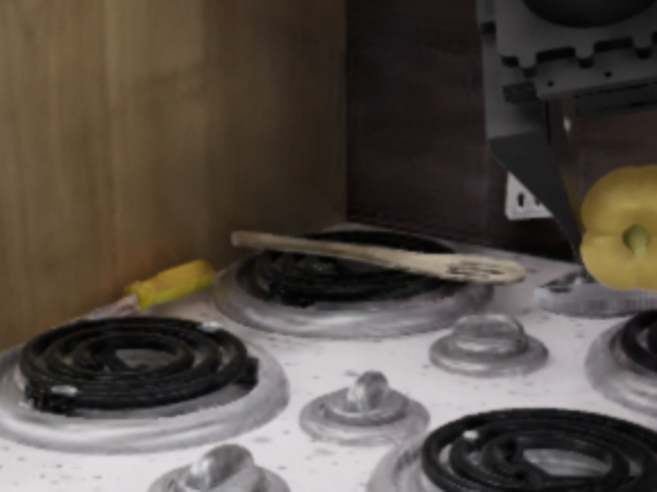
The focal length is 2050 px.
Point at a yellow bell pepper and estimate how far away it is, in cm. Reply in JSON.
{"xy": [635, 234], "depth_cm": 75.7}
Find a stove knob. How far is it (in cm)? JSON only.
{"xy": [363, 402], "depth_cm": 82.1}
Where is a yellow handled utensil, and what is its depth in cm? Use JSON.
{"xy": [202, 277], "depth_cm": 99.6}
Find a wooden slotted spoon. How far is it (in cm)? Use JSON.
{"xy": [436, 264], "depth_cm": 97.0}
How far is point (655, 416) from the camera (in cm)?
83.7
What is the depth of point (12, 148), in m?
0.899
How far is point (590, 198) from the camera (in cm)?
76.7
